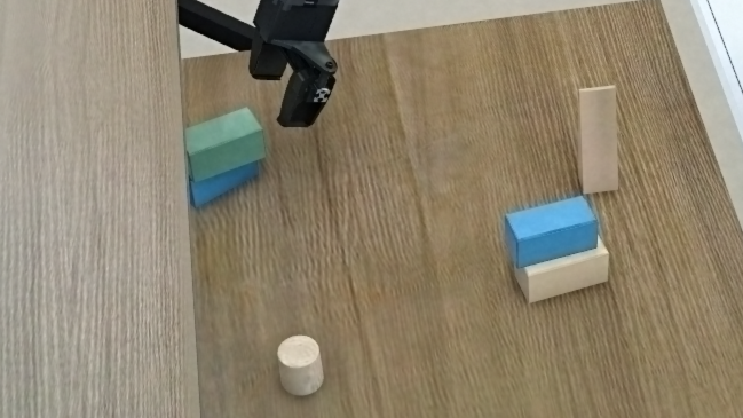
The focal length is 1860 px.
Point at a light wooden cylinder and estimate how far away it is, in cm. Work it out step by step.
Location: (298, 375)
Opposite edges: (296, 335), (304, 394)
Span in pixels = √((304 − 296)² + (394 − 335)²) = 60 px
Real span ≈ 4.1 cm
Distance = focal length × real span / span in pixels = 1860 × 4.1 / 60 = 127.1 cm
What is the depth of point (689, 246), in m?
1.386
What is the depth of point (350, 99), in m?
1.526
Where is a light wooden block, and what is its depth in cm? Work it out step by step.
Location: (538, 283)
Opposite edges: (519, 286), (608, 256)
Span in pixels = √((608 − 519)² + (286 − 256)²) = 94 px
Real span ≈ 6.9 cm
Distance = focal length × real span / span in pixels = 1860 × 6.9 / 94 = 136.5 cm
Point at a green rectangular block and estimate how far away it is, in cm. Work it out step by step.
Location: (237, 131)
Opposite edges: (213, 118), (232, 169)
Span in pixels = √((232 − 213)² + (169 − 118)²) = 54 px
Real span ≈ 4.2 cm
Distance = focal length × real span / span in pixels = 1860 × 4.2 / 54 = 144.7 cm
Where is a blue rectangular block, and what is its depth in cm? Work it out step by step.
Location: (563, 234)
Opposite edges: (506, 242), (597, 219)
Span in pixels = √((597 − 506)² + (242 − 219)²) = 94 px
Real span ≈ 6.8 cm
Distance = focal length × real span / span in pixels = 1860 × 6.8 / 94 = 134.6 cm
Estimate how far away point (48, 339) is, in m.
1.172
